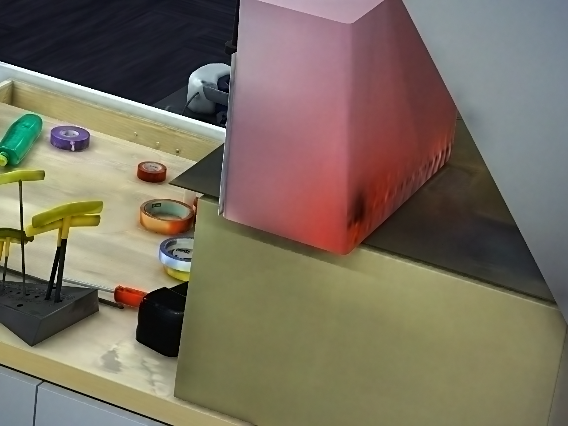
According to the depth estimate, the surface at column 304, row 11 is 240 cm from the camera.
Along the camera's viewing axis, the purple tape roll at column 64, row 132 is 362 cm out.
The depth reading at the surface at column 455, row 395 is 262 cm.
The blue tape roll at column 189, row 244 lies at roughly 321 cm from the camera.
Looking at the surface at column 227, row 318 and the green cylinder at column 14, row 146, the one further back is the green cylinder at column 14, row 146.
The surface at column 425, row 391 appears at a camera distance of 264 cm.
